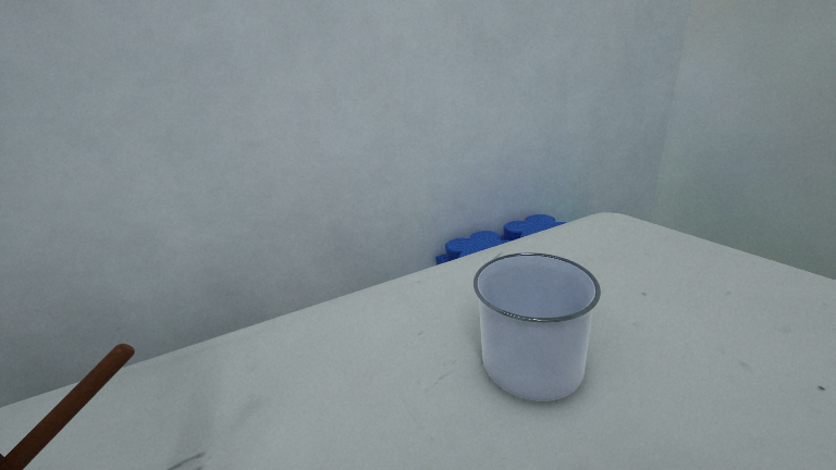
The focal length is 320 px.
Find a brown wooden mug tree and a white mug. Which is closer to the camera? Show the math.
Brown wooden mug tree: at (36, 444), depth ≈ 13.9 cm
White mug: at (548, 366), depth ≈ 26.9 cm
Comparison: 13.9 < 26.9
Answer: brown wooden mug tree
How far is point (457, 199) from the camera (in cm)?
70.6
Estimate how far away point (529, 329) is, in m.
0.256
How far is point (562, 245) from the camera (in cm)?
54.4
